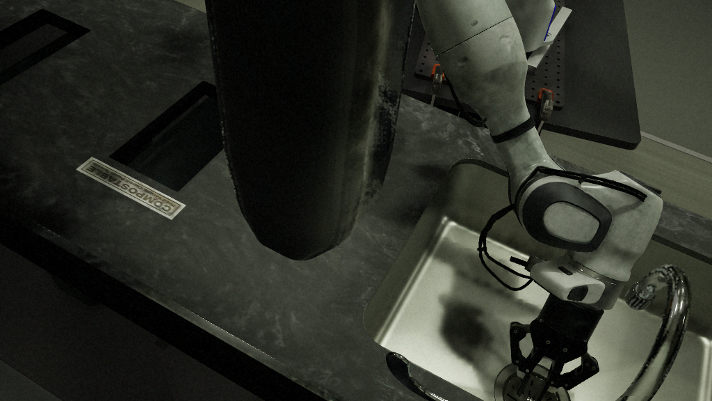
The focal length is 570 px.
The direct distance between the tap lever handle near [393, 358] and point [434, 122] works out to 0.530 meters.
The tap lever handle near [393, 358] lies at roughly 0.606 meters from the camera.
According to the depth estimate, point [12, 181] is 0.843 meters from the camera.
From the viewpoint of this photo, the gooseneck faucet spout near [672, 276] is 0.477 meters away.
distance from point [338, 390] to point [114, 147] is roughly 0.529 meters
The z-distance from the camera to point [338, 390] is 0.685 meters.
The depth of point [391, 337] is 0.895 meters.
